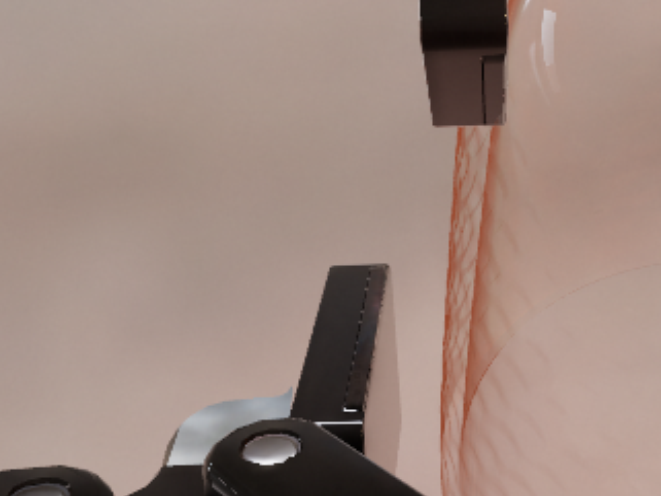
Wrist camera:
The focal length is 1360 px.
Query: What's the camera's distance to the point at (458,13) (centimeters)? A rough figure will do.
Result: 10 centimeters
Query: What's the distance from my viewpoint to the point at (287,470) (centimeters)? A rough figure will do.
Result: 11 centimeters
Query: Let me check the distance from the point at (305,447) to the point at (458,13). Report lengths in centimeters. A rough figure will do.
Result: 4 centimeters
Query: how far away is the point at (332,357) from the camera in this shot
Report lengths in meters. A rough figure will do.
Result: 0.13 meters
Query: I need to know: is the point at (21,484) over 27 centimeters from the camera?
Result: nope
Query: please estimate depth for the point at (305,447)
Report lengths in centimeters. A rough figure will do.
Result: 11 centimeters
